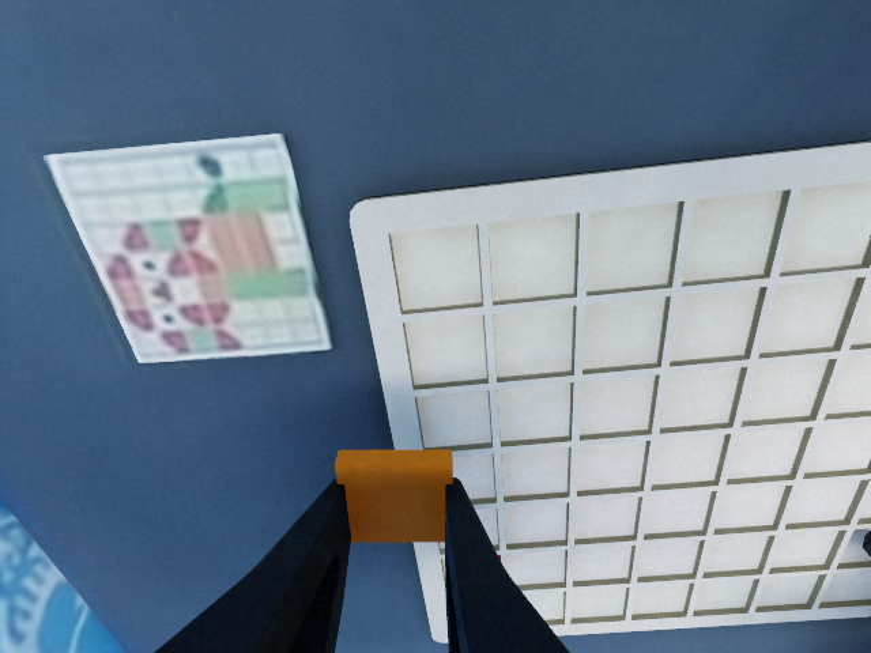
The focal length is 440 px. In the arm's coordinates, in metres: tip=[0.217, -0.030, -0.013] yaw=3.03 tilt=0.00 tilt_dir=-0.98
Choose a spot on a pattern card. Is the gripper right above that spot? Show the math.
Pattern card: pixel (202, 222)
Going straight down, the gripper lands at: (410, 377)
Error right in the image ≈ -0.060 m
Error up in the image ≈ 0.052 m
Image right, in the arm's axes = (cos(yaw), sin(yaw)) = (cos(3.03), sin(3.03)) = (-0.994, 0.111)
Image up, in the arm's axes = (-sin(yaw), cos(yaw)) = (-0.111, -0.994)
Move = error right * image right + error up * image up = -0.060 * (-0.994, 0.111) + 0.052 * (-0.111, -0.994) = (0.054, -0.058) m
Target = tip + move = (0.217, -0.030) + (0.054, -0.058) = (0.271, -0.088) m
Length of the move = sqrt(0.054^2 + (-0.058)^2) = 0.079 m
Lined up (within 0.02 m)? 0.079 >= 0.02, so no
